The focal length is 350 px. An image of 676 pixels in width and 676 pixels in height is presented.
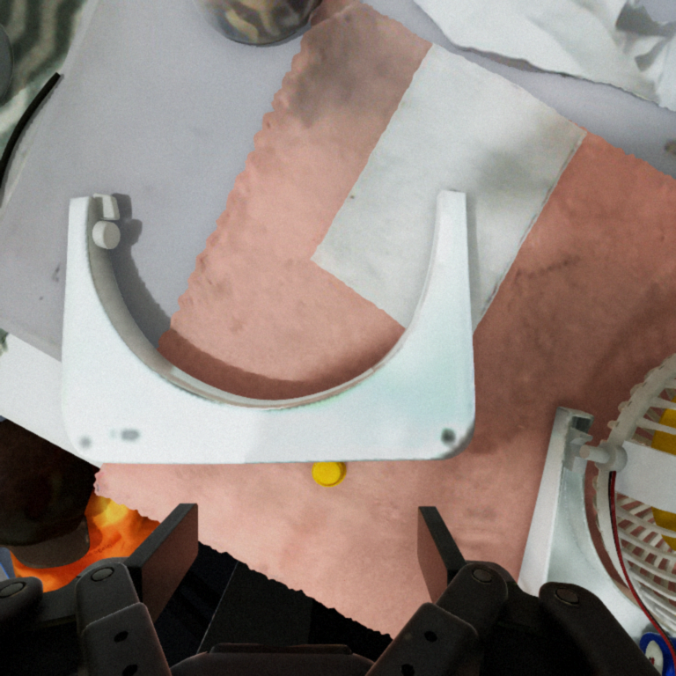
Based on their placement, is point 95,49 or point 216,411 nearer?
point 216,411

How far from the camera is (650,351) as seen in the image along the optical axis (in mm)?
187

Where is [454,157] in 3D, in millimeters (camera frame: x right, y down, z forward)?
(61, -94, 183)

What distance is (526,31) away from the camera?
0.575ft

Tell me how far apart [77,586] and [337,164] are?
19.5cm

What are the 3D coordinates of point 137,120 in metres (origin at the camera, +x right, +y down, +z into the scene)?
(-0.108, -0.118, 0.189)

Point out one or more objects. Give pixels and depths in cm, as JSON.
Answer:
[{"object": "flat white wipe", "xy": [381, 228], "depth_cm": 18.5}, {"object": "white fan", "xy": [630, 473], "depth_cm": 15.4}, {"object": "black cable", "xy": [45, 88], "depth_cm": 18.6}]

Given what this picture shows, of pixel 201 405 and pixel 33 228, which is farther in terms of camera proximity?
pixel 33 228

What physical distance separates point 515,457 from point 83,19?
0.331 metres

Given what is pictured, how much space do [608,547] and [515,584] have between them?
114 mm

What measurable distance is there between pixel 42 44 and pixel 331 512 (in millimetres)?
299

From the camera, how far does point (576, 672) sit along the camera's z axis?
80mm

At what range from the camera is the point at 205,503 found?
193mm

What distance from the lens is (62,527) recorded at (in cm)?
48.3

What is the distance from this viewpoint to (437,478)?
0.626ft

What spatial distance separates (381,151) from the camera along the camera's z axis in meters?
0.183

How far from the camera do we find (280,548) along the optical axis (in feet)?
0.635
